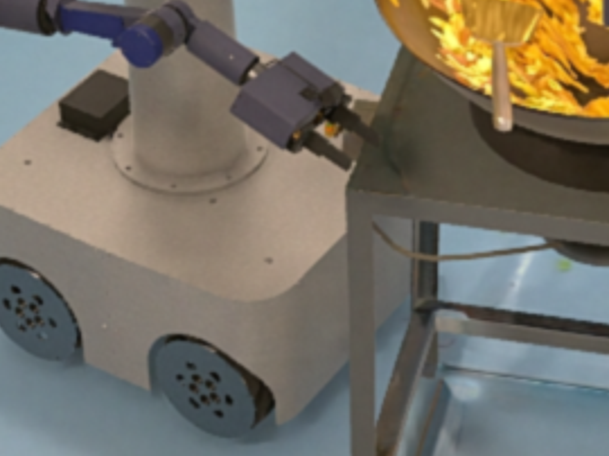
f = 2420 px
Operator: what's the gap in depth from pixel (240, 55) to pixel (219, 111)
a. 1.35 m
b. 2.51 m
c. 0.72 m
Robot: c.
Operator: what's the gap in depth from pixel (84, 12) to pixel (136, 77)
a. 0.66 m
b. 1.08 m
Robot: a.
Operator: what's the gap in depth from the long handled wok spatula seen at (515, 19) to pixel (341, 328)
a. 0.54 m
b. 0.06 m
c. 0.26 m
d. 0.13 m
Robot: a.
